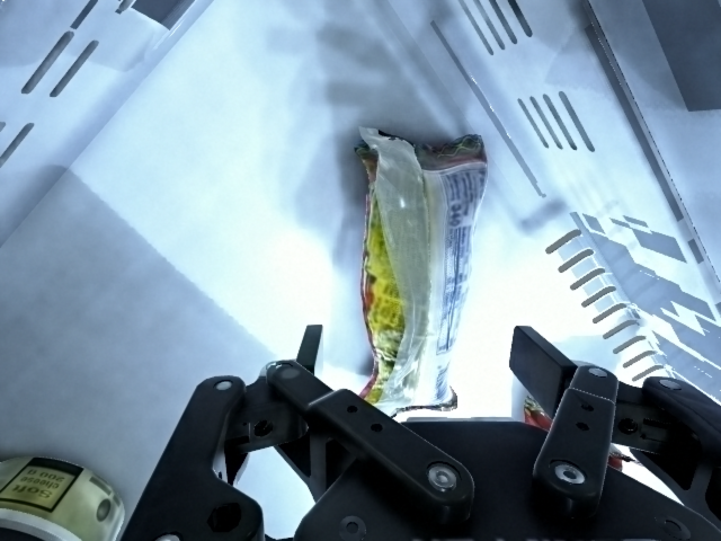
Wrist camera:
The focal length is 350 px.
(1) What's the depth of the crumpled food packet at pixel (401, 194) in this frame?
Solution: 15.7 cm.
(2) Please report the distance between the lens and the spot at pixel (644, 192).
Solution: 13.3 cm.
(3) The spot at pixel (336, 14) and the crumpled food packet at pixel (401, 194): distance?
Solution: 8.8 cm.
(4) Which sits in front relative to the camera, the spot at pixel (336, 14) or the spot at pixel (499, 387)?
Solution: The spot at pixel (336, 14).
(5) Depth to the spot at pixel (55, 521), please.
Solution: 22.8 cm.
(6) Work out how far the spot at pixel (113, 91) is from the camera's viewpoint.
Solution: 16.6 cm.
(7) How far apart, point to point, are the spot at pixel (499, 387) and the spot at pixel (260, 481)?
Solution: 19.4 cm.
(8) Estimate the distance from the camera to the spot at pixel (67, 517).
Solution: 23.4 cm.
